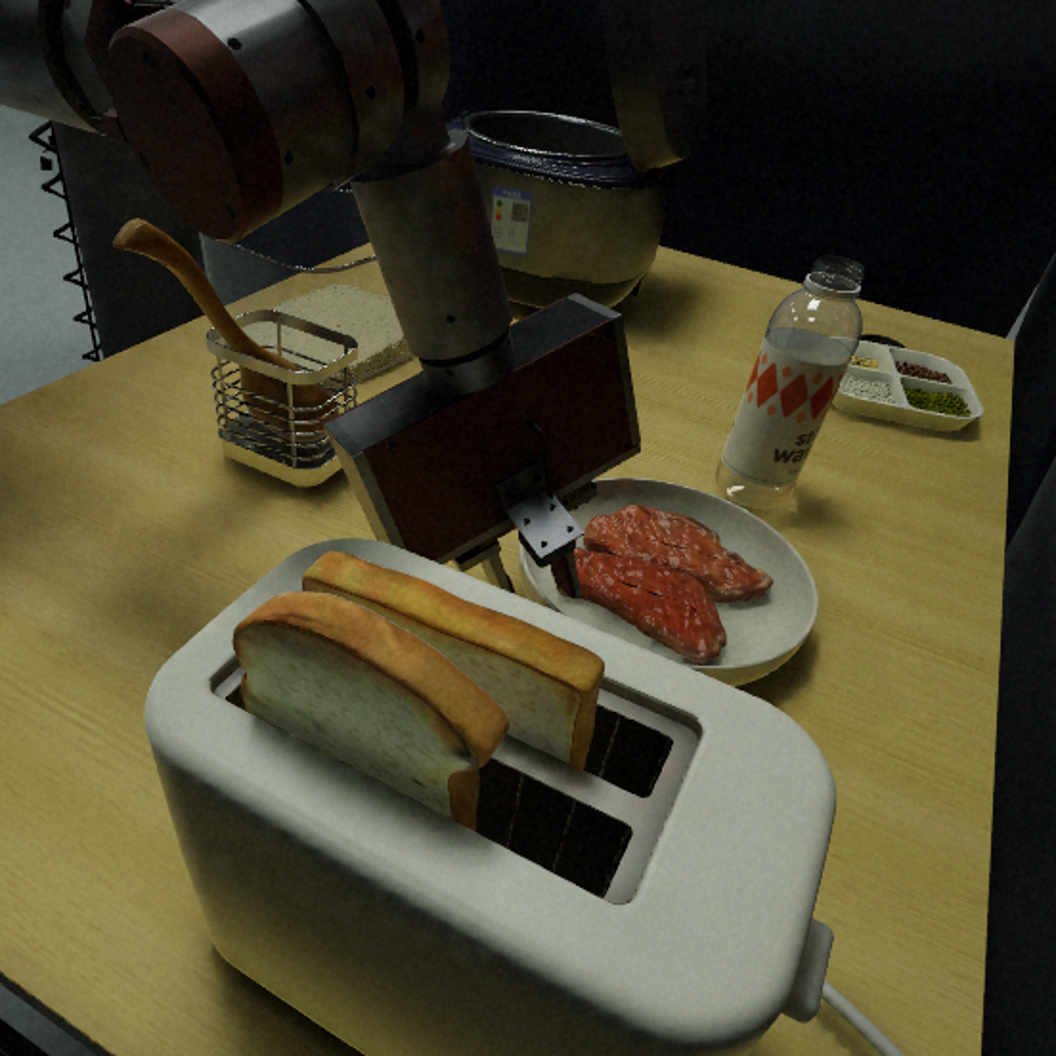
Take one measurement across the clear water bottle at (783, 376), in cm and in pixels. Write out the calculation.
Real size ~ 6.6 cm
Edges: (754, 363), (833, 399)
Size in pixels = sqrt((833 - 754)**2 + (399 - 363)**2) = 87 px
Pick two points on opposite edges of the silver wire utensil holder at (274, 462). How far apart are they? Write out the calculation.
Real size ~ 13.4 cm
Edges: (282, 312), (282, 480)
Size in pixels = 480 - 312 = 168 px
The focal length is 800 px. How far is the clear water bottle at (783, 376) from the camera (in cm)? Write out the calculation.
Depth = focal length * real size / size in pixels = 800 * 6.6 / 87 = 60.7 cm
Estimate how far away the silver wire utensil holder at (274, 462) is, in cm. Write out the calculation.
Depth = focal length * real size / size in pixels = 800 * 13.4 / 168 = 63.8 cm
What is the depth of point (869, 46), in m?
1.228
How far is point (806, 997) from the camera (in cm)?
25.0
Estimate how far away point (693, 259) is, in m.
1.154
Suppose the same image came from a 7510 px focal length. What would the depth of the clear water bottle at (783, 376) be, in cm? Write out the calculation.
Depth = focal length * real size / size in pixels = 7510 * 6.6 / 87 = 569.7 cm
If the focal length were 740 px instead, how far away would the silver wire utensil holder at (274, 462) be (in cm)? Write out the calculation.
Depth = focal length * real size / size in pixels = 740 * 13.4 / 168 = 59.0 cm
